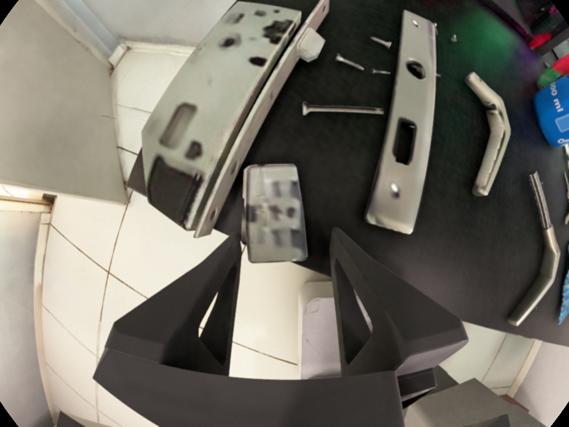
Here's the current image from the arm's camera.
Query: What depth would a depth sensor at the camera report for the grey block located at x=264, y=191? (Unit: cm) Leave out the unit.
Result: 10.9
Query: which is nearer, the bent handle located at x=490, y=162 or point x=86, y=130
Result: bent handle located at x=490, y=162
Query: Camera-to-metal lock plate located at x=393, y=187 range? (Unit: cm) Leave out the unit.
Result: 11.7
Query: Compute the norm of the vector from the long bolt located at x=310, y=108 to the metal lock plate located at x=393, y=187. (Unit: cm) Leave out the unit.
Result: 6.3
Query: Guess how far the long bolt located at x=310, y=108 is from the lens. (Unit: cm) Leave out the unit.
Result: 12.1
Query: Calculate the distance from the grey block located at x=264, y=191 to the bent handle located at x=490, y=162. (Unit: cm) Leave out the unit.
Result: 15.2
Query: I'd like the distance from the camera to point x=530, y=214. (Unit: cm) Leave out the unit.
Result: 12.5
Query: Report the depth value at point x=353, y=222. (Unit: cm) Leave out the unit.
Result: 12.4
